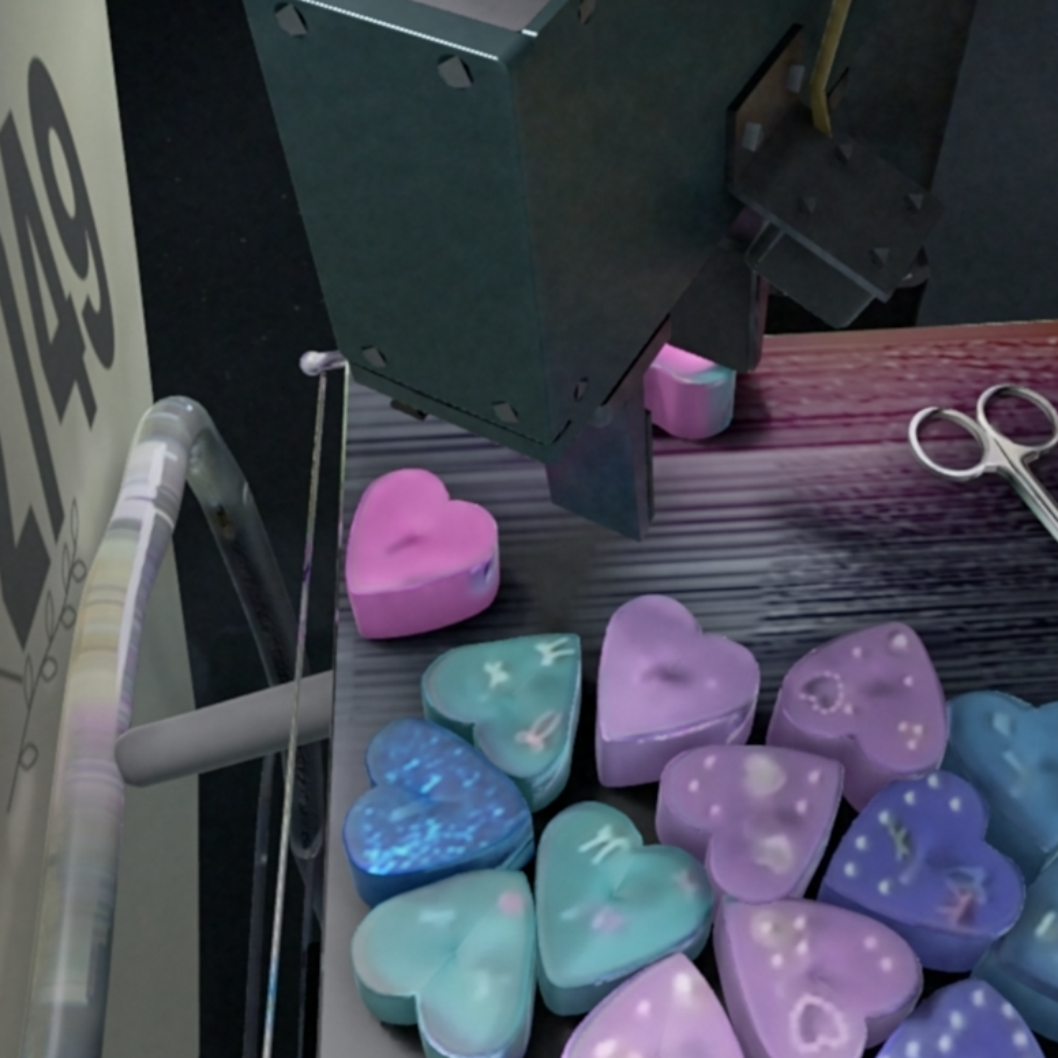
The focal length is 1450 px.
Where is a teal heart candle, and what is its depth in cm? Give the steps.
Pixel: (595, 937)
Opposite edges: (534, 908), (713, 908)
Apparent size = 713 - 534 = 179 px
Real size ≈ 3.9 cm
Distance from the camera = focal length × real size / apparent size = 1450 × 3.9 / 179 = 31.6 cm
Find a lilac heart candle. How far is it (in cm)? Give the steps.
Pixel: (817, 1004)
Opposite edges: (714, 924), (872, 1047)
Apparent size = √((872 - 714)² + (1047 - 924)²) = 200 px
Real size ≈ 4.1 cm
Distance from the camera = focal length × real size / apparent size = 1450 × 4.1 / 200 = 29.7 cm
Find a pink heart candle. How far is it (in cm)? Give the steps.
Pixel: (432, 584)
Opposite edges: (422, 470), (422, 631)
Apparent size = 631 - 470 = 161 px
Real size ≈ 4.3 cm
Distance from the camera = focal length × real size / apparent size = 1450 × 4.3 / 161 = 38.7 cm
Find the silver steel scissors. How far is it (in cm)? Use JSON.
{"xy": [994, 453], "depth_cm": 41.3}
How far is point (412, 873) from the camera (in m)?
0.323
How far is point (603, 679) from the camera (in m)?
0.349
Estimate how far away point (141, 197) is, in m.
2.174
